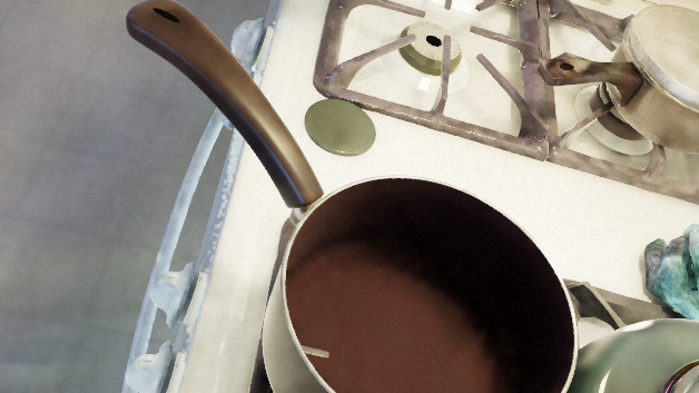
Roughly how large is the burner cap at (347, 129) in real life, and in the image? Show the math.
Physical size ≈ 6.7 cm
Opposite edges: (305, 113), (375, 141)
Size in the image = √((375 − 305)² + (141 − 113)²) = 75 px
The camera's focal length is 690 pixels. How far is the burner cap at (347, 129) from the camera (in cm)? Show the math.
Distance = focal length × physical size / size in the image = 690 × 6.7 / 75 = 61.6 cm
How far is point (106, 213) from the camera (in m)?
1.593
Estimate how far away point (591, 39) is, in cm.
83.3
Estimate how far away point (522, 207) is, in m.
0.629
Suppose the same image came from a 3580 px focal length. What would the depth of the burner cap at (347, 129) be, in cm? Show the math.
Distance = focal length × physical size / size in the image = 3580 × 6.7 / 75 = 319.8 cm
